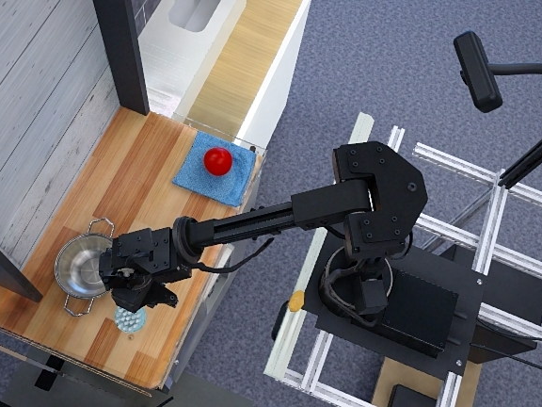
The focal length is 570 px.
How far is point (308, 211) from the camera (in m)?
0.52
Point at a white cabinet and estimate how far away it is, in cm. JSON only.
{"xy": [288, 52], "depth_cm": 122.3}
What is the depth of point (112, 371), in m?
0.79
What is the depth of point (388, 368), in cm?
133.4
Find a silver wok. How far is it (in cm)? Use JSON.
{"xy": [81, 271], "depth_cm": 83.1}
